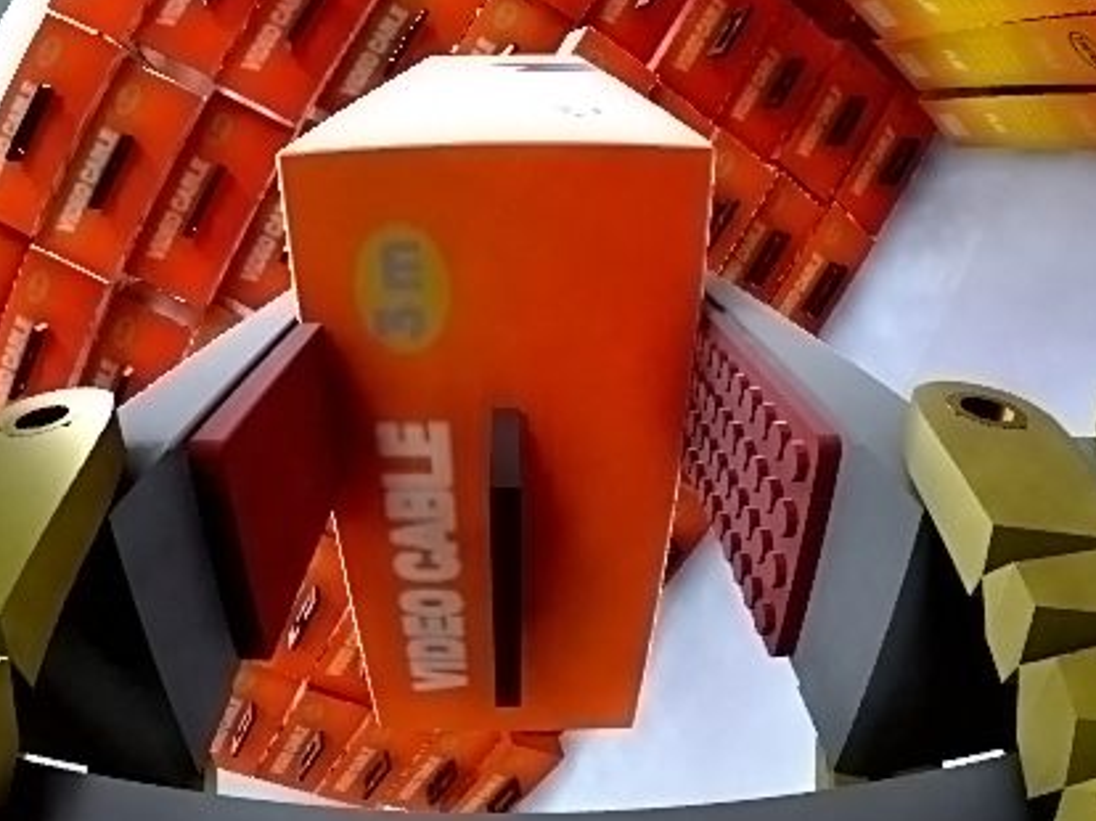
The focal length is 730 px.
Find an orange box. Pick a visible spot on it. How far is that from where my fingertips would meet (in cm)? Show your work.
Where the fingertips would meet: pixel (512, 348), depth: about 10.5 cm
Orange box: pixel (488, 223), depth: about 7.4 cm
Ahead = object depth - fingertip depth = 7.4 - 10.5 = -3.1 cm
Right of the fingertips: about -0.3 cm
Down from the fingertips: about -1.0 cm
Straight-line distance = sqrt(ahead^2 + right^2 + down^2) = sqrt((-3.1)^2 + (-0.3)^2 + (-1.0)^2) = 3.3 cm
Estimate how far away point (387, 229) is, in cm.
7.5
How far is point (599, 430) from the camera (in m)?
0.088
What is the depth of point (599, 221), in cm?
7.4
